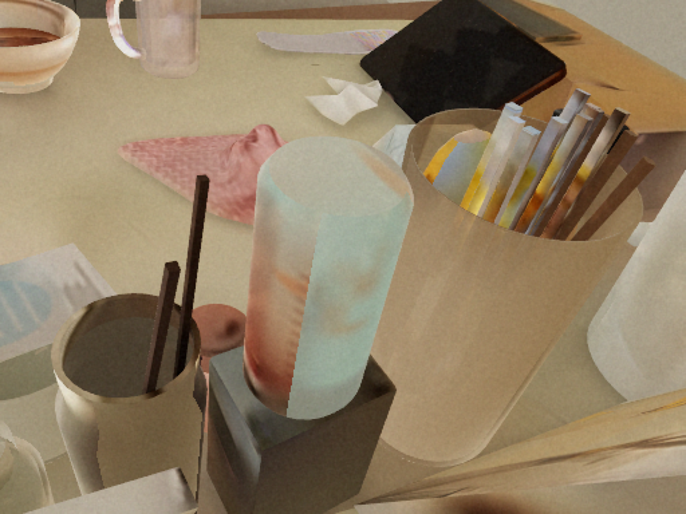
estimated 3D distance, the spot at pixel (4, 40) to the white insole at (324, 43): 43.8 cm.
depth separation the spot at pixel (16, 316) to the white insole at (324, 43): 56.9 cm.
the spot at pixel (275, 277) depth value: 23.8 cm.
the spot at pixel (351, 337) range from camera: 25.7 cm.
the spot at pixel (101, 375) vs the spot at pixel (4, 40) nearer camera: The spot at pixel (101, 375).
